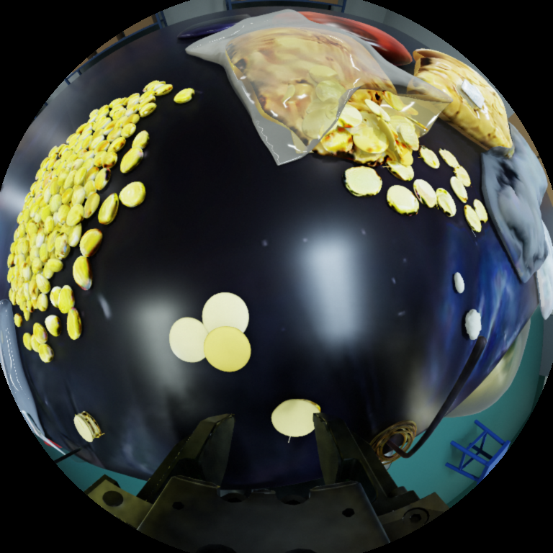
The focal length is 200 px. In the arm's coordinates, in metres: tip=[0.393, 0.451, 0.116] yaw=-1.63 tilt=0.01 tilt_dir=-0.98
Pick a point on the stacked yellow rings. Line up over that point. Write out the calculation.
Stacked yellow rings: at (386, 433)
Where the gripper would land: (272, 392)
Error right in the picture ~ 0.095 m
Error up in the picture ~ -0.050 m
Picture right, in the arm's axes = (cos(yaw), sin(yaw)) = (cos(-1.63), sin(-1.63)) = (-0.059, -0.998)
Picture up, in the arm's axes = (-sin(yaw), cos(yaw)) = (0.998, -0.059)
Move = error right * picture right + error up * picture up = 0.095 * (-0.059, -0.998) + (-0.050) * (0.998, -0.059) = (-0.056, -0.092) m
New position = tip + move = (0.393, 0.451) + (-0.056, -0.092) = (0.337, 0.359) m
Length of the move = sqrt((-0.056)**2 + (-0.092)**2) = 0.108 m
Already lined up (within 0.02 m)? 0.108 >= 0.02, so no
